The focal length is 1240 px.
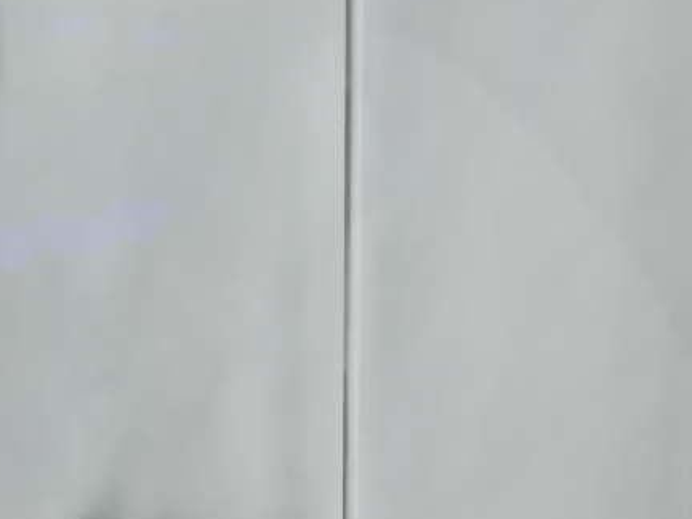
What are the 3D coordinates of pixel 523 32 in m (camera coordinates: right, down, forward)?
(0.041, -0.053, 0.304)

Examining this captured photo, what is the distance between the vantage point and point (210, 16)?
20.1cm

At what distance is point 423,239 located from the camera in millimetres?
271

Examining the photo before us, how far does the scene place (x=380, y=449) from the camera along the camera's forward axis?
0.866 feet

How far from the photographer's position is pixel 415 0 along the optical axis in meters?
0.258

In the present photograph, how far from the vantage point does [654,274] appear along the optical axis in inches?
16.19

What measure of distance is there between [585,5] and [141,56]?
0.178 meters

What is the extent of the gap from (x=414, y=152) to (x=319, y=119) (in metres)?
0.038

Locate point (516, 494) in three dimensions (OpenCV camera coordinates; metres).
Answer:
(0.045, 0.063, 0.332)

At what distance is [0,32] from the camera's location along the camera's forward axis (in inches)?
6.44

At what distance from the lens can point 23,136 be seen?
0.168 meters

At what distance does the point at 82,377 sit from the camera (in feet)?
0.598

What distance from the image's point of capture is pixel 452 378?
291mm

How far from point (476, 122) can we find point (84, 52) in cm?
12.9

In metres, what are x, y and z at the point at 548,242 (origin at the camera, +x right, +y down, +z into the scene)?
(0.053, -0.004, 0.332)
